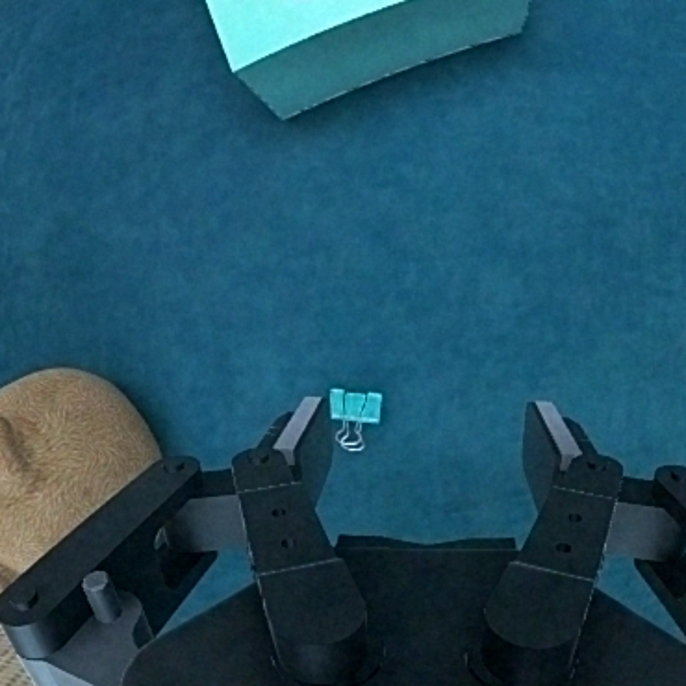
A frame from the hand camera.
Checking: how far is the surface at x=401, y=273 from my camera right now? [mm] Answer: 319 mm.
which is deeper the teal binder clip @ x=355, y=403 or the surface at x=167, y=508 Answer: The teal binder clip @ x=355, y=403.
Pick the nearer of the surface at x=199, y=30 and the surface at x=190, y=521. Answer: The surface at x=190, y=521.
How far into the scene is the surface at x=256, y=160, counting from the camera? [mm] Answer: 325 mm.
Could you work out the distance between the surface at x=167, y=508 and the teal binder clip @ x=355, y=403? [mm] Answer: 230 mm.
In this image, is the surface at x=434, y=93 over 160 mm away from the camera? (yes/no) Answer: Yes.
